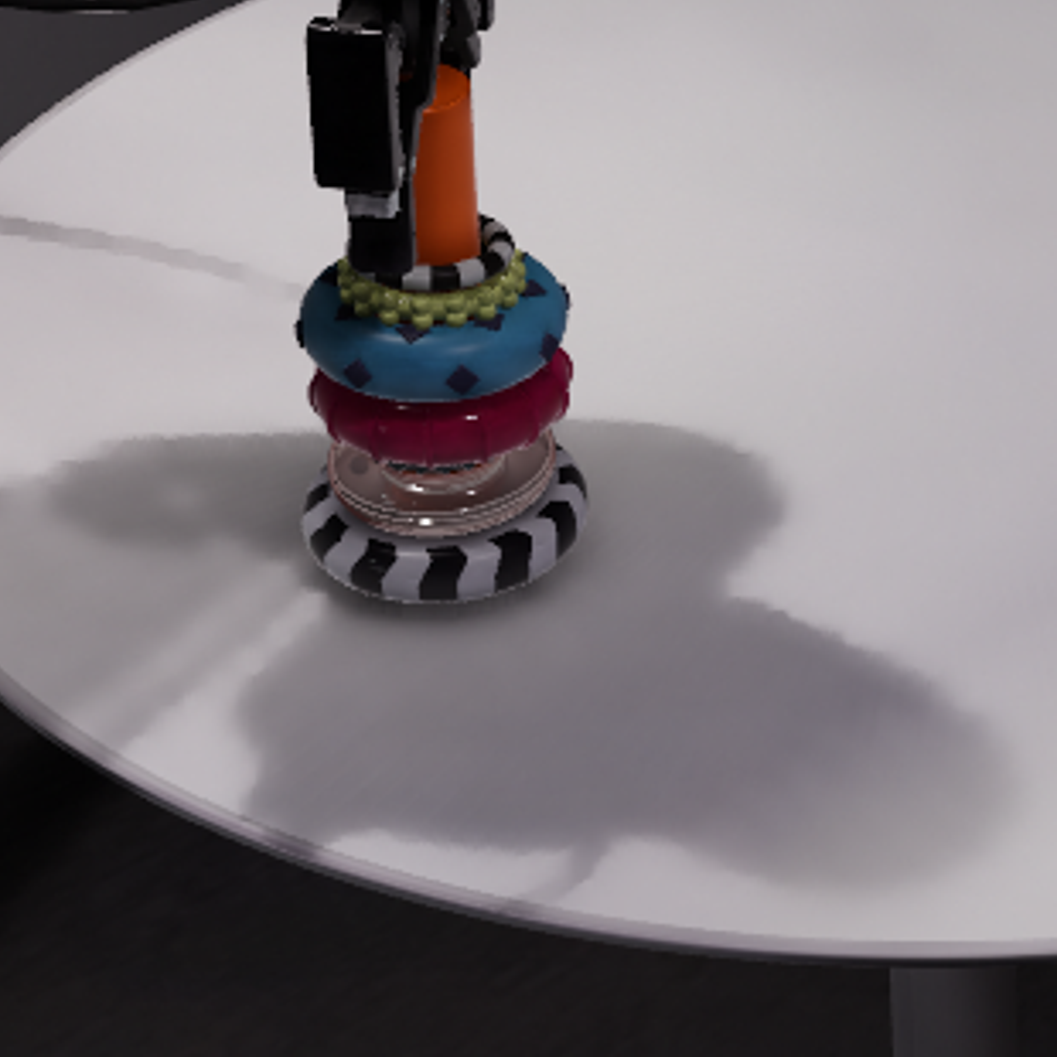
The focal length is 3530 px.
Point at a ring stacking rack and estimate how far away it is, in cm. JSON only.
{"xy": [537, 547], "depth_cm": 129.0}
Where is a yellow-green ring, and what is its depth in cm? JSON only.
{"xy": [383, 305], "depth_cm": 124.7}
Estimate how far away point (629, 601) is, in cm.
129.5
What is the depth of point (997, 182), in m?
1.60
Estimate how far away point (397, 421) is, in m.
1.26
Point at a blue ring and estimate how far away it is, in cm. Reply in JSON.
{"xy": [359, 359], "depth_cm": 124.6}
